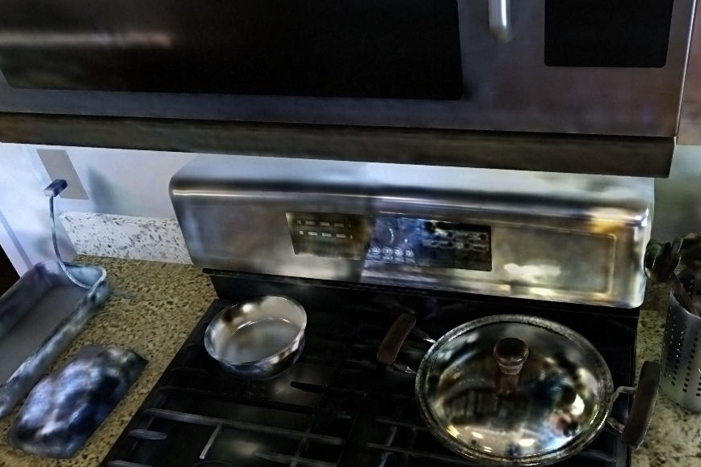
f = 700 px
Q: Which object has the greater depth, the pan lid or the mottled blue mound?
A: The mottled blue mound
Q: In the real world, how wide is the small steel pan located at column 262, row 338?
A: 165 millimetres
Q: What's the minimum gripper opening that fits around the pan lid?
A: 269 millimetres
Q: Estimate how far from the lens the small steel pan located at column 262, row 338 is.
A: 1209 millimetres
